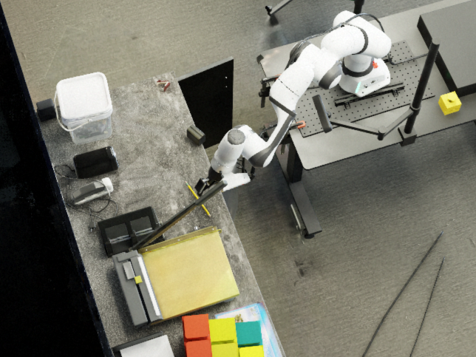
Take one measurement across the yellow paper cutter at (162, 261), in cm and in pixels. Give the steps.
Real size ≈ 42.4 cm
Endpoints: (117, 276), (221, 242)
Apparent size = √((221 - 117)² + (276 - 242)²) = 109 px
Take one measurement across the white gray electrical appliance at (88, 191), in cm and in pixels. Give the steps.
Real size ≈ 14.2 cm
Endpoints: (71, 198), (103, 186)
Apparent size = √((103 - 71)² + (198 - 186)²) = 34 px
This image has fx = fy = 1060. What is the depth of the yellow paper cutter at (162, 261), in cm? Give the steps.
Depth = focal length × real size / apparent size = 1060 × 42.4 / 109 = 412.3 cm
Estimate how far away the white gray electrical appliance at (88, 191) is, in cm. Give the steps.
Depth = focal length × real size / apparent size = 1060 × 14.2 / 34 = 442.7 cm
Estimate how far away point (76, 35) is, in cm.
564.8
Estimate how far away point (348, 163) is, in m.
5.277
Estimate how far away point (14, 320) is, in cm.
493.0
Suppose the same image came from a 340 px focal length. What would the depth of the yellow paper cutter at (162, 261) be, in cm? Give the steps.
Depth = focal length × real size / apparent size = 340 × 42.4 / 109 = 132.3 cm
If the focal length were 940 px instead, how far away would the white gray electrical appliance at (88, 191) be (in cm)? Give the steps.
Depth = focal length × real size / apparent size = 940 × 14.2 / 34 = 392.6 cm
